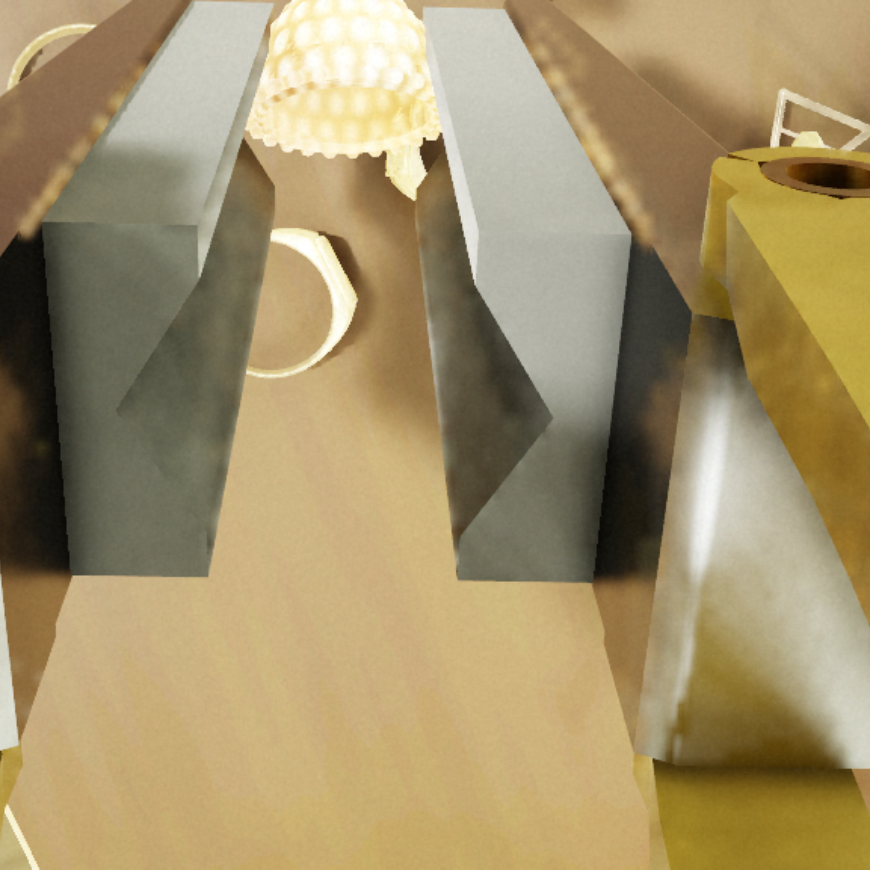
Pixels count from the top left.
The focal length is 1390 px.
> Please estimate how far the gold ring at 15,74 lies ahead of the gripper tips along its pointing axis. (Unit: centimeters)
4.9 centimetres.
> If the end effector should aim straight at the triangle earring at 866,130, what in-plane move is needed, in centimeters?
Right by 7.0 centimetres, then down by 1.6 centimetres.
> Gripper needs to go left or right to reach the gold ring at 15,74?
Left.
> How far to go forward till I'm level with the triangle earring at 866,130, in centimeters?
5.8 centimetres.
